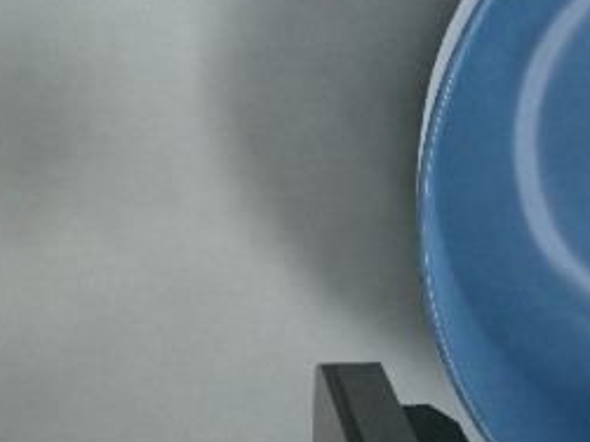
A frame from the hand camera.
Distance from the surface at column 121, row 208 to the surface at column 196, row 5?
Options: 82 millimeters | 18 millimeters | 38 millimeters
38 millimeters
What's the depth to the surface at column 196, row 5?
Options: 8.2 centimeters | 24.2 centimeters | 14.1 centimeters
24.2 centimeters
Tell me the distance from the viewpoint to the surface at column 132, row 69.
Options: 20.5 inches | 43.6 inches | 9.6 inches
9.6 inches
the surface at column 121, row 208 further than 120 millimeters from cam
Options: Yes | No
Yes
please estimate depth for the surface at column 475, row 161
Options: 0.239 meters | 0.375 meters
0.239 meters
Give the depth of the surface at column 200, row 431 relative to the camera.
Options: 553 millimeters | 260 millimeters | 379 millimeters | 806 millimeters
260 millimeters
